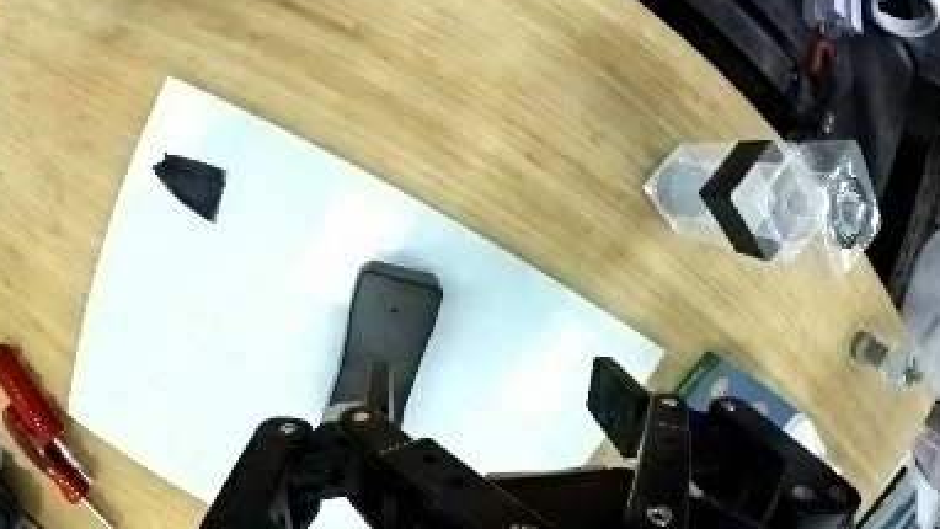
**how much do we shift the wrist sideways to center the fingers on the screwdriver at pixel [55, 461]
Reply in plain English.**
For the screwdriver at pixel [55, 461]: 357 millimeters to the left.

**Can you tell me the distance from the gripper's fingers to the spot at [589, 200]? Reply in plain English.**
roughly 163 millimeters

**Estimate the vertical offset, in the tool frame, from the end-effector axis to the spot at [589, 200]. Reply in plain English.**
For the arm to point straight at the spot at [589, 200], its up/down shift in the gripper frame is 60 millimeters up.

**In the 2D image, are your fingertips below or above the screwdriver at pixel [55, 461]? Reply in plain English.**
The fingertips appear above the screwdriver at pixel [55, 461] in the 2D image.

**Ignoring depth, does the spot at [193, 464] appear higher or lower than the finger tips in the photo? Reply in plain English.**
The spot at [193, 464] is lower in the photo.

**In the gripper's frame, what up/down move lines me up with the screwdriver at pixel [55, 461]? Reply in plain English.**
The gripper's vertical error to the screwdriver at pixel [55, 461], expressed in its own frame, is 159 millimeters down.

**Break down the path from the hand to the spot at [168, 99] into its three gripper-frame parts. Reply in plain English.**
It needs 189 millimeters to the left, 131 millimeters up and 123 millimeters forward.

